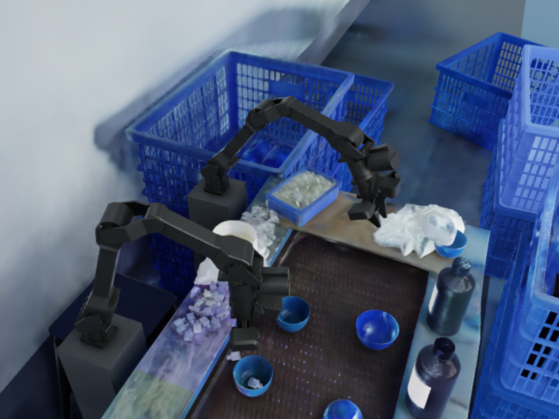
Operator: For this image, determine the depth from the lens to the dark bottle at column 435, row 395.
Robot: About 3.5 feet from the camera.
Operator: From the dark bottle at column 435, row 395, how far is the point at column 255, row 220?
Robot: approx 2.4 feet
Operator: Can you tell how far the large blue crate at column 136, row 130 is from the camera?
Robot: 6.6 feet or so.
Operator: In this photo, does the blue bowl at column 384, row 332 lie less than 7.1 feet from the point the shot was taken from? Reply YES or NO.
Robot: YES.
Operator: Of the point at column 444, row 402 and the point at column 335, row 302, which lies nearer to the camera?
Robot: The point at column 444, row 402.
